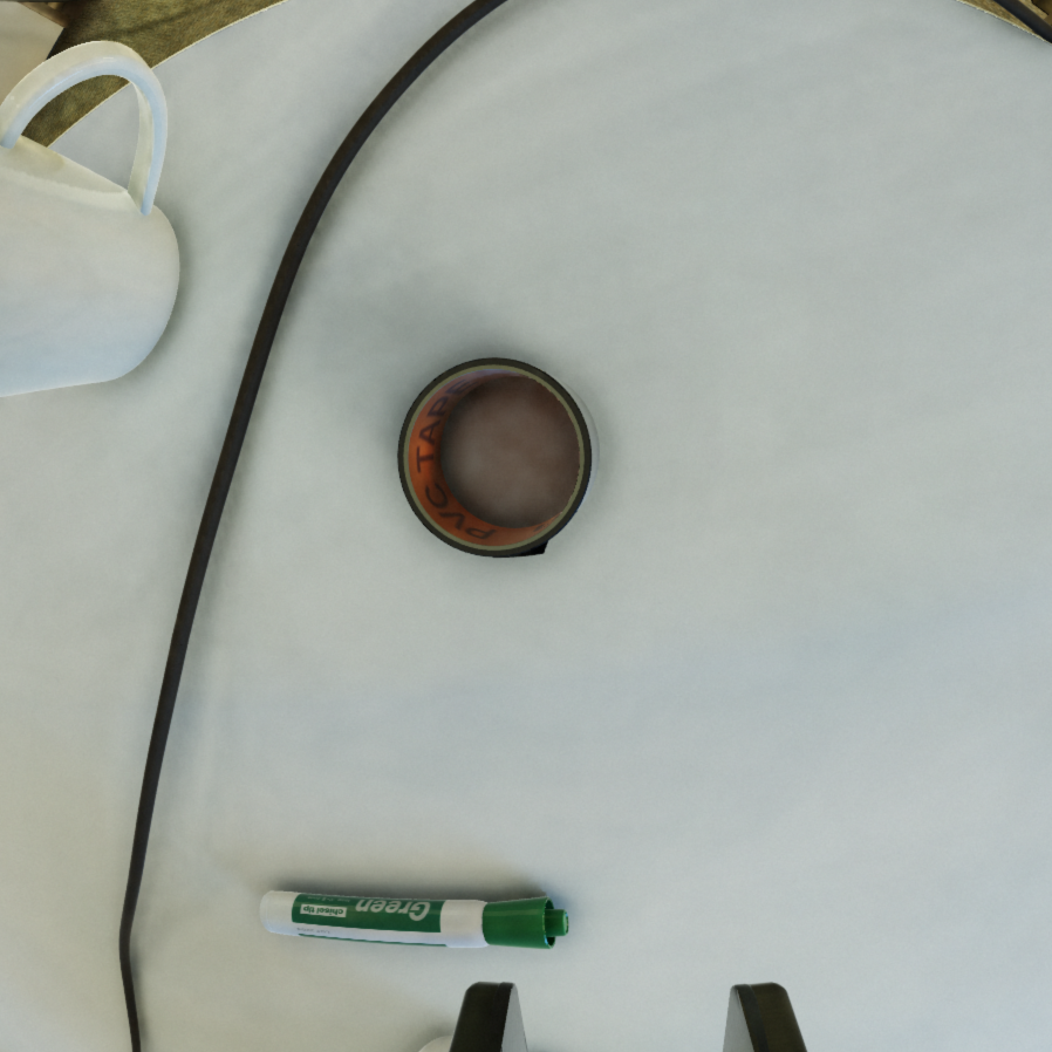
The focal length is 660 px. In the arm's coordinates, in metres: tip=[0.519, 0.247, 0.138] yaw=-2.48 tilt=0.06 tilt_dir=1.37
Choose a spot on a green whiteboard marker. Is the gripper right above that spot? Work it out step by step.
Green whiteboard marker: pixel (411, 928)
Spot straight below the gripper: (639, 706)
Gap right in the image ≈ -0.077 m
Gap up in the image ≈ -0.083 m
Image right, in the arm's axes = (cos(yaw), sin(yaw)) = (cos(-2.48), sin(-2.48)) = (-0.789, -0.614)
Image up, in the arm's axes = (-sin(yaw), cos(yaw)) = (0.614, -0.789)
Move = gap right × image right + gap up × image up = -0.077 × (-0.789, -0.614) + (-0.083) × (0.614, -0.789) = (0.010, 0.113) m
Target = tip + move = (0.519, 0.247) + (0.010, 0.113) = (0.529, 0.360) m
Distance to move = √(0.010² + 0.113²) = 0.113 m
Lined up (within 0.02 m)? 0.113 ≥ 0.02, so no
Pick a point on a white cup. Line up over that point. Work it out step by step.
White cup: pixel (11, 278)
Spot straight below the gripper: (639, 706)
Gap right in the image ≈ -0.144 m
Gap up in the image ≈ 0.126 m
Image right, in the arm's axes = (cos(yaw), sin(yaw)) = (cos(-2.48), sin(-2.48)) = (-0.789, -0.614)
Image up, in the arm's axes = (-sin(yaw), cos(yaw)) = (0.614, -0.789)
Move = gap right × image right + gap up × image up = -0.144 × (-0.789, -0.614) + 0.126 × (0.614, -0.789) = (0.191, -0.011) m
Target = tip + move = (0.519, 0.247) + (0.191, -0.011) = (0.710, 0.236) m
Distance to move = √(0.191² + (-0.011)²) = 0.191 m
Lined up before the move (within 0.02 m)? 0.191 ≥ 0.02, so no
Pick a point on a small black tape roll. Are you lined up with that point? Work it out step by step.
Small black tape roll: pixel (429, 480)
Spot straight below the gripper: (639, 706)
Gap right in the image ≈ -0.056 m
Gap up in the image ≈ 0.069 m
Image right, in the arm's axes = (cos(yaw), sin(yaw)) = (cos(-2.48), sin(-2.48)) = (-0.789, -0.614)
Image up, in the arm's axes = (-sin(yaw), cos(yaw)) = (0.614, -0.789)
Move = gap right × image right + gap up × image up = -0.056 × (-0.789, -0.614) + 0.069 × (0.614, -0.789) = (0.087, -0.020) m
Target = tip + move = (0.519, 0.247) + (0.087, -0.020) = (0.606, 0.227) m
Distance to move = √(0.087² + (-0.020)²) = 0.089 m
Lined up (within 0.02 m)? 0.089 ≥ 0.02, so no
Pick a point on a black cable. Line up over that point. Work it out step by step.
Black cable: pixel (212, 519)
Spot straight below the gripper: (639, 706)
Gap right in the image ≈ -0.132 m
Gap up in the image ≈ 0.058 m
Image right, in the arm's axes = (cos(yaw), sin(yaw)) = (cos(-2.48), sin(-2.48)) = (-0.789, -0.614)
Image up, in the arm's axes = (-sin(yaw), cos(yaw)) = (0.614, -0.789)
Move = gap right × image right + gap up × image up = -0.132 × (-0.789, -0.614) + 0.058 × (0.614, -0.789) = (0.140, 0.035) m
Target = tip + move = (0.519, 0.247) + (0.140, 0.035) = (0.659, 0.282) m
Distance to move = √(0.140² + 0.035²) = 0.144 m
Lined up before the move (within 0.02 m)? 0.144 ≥ 0.02, so no
